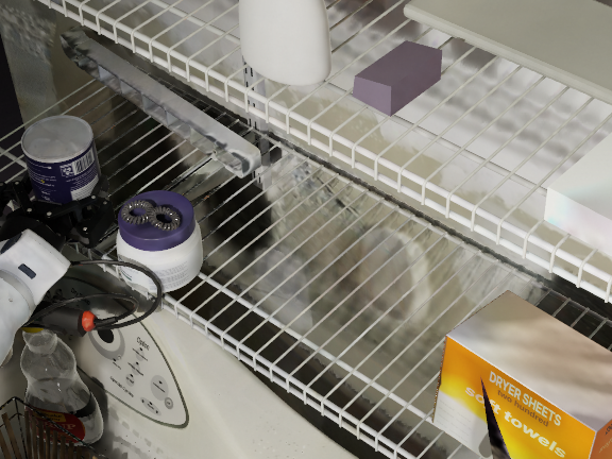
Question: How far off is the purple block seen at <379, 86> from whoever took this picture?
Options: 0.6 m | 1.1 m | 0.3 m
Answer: 1.1 m

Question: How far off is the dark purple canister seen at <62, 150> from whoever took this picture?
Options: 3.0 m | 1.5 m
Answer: 1.5 m

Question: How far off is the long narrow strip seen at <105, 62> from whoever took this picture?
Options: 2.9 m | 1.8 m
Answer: 1.8 m

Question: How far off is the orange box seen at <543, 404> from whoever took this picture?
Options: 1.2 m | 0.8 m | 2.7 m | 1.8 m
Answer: 1.2 m

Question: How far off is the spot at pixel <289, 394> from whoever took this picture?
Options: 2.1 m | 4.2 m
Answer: 2.1 m

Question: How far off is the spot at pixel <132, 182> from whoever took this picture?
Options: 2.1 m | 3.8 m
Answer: 2.1 m

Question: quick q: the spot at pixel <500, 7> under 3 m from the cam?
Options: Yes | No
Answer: Yes

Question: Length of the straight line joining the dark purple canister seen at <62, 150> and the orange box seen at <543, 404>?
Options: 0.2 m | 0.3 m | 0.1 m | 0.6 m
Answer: 0.6 m

